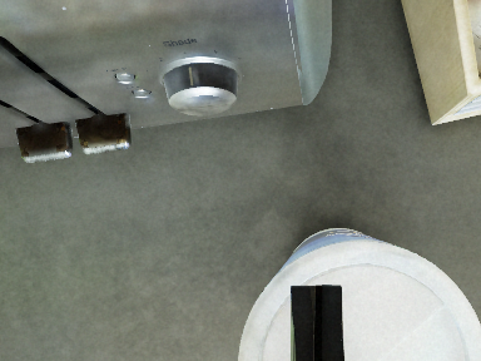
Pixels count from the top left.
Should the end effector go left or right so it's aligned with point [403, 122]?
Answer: right
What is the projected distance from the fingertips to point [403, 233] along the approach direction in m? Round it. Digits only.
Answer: 0.16
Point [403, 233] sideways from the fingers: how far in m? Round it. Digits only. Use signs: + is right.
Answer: +0.06
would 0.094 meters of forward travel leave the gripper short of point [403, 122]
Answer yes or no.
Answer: yes
